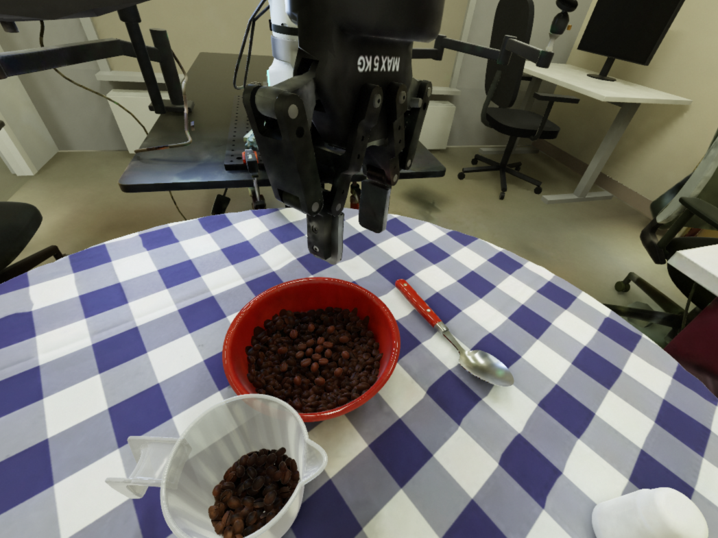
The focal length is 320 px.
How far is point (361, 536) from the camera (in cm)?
23.9
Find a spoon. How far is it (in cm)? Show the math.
Pixel: (470, 359)
Opposite edges: (410, 303), (507, 386)
Size in pixels = sqrt((507 - 410)**2 + (386 - 303)**2) = 128 px
True size ~ 14.7 cm
Distance from the camera = focal length * true size / size in pixels = 320 * 14.7 / 128 = 36.8 cm
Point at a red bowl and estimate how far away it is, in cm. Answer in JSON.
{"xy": [236, 338], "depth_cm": 30.0}
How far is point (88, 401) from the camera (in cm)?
29.1
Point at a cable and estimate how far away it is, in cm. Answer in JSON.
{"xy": [187, 134], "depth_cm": 61.5}
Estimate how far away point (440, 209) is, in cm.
211.2
